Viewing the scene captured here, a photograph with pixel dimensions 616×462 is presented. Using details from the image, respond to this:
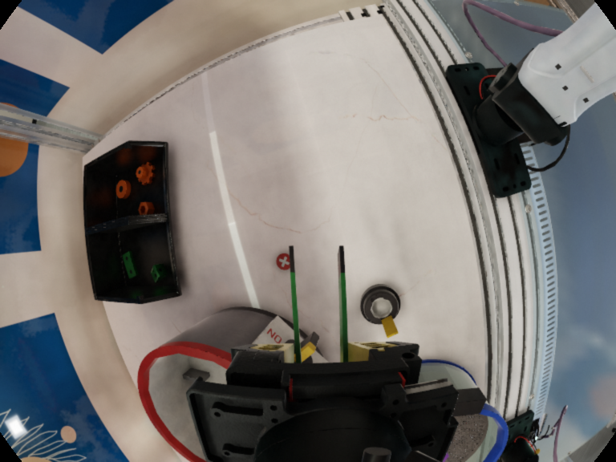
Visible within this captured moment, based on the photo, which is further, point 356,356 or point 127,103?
point 127,103

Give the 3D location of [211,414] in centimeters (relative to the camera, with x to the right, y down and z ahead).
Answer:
(-3.3, 6.3, 6.7)

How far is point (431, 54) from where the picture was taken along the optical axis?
289 mm

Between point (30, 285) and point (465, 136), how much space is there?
0.767 metres

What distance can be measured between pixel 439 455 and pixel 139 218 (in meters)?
0.400

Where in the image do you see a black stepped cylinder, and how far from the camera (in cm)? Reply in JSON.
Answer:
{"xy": [384, 305], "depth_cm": 30.2}

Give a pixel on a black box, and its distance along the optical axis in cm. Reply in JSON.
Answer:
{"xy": [111, 241], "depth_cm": 37.1}

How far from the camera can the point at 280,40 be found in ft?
1.077

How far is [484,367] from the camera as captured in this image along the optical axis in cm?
28.7

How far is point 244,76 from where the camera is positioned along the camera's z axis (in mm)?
340

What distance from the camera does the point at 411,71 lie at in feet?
0.971

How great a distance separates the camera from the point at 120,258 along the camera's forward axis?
0.389 meters

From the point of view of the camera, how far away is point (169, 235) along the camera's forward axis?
34.1 cm

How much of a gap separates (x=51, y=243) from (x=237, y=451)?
21.98 inches

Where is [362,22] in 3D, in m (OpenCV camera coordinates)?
(0.088, -0.336, 0.304)

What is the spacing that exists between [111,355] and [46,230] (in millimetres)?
303

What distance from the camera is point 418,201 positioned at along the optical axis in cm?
30.3

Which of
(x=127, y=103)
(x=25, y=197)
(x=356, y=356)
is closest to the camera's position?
(x=356, y=356)

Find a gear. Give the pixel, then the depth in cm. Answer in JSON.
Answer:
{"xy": [146, 172], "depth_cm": 35.7}

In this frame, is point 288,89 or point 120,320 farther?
point 120,320
